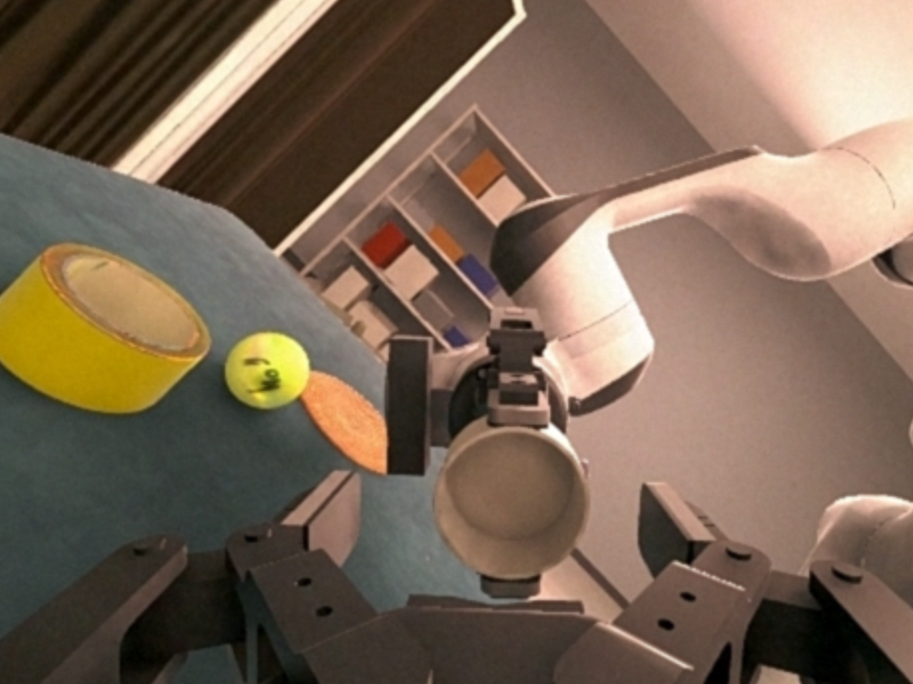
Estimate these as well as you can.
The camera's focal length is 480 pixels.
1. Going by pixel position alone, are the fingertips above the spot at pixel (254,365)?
No.
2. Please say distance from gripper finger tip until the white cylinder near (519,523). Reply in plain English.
approx 4.6 centimetres
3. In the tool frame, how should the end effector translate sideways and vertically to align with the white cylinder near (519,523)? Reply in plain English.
Aligning the claw with the white cylinder near (519,523) in the gripper's own frame takes 0.7 centimetres to the right and 2.6 centimetres down.
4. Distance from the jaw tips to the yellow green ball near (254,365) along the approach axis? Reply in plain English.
About 23.3 centimetres.
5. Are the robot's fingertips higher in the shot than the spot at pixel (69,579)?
Yes.
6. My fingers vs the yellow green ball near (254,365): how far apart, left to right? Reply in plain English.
Something like 20.1 centimetres to the left.
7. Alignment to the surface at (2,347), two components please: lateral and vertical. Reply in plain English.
Roughly 26.9 centimetres to the left and 3.7 centimetres up.
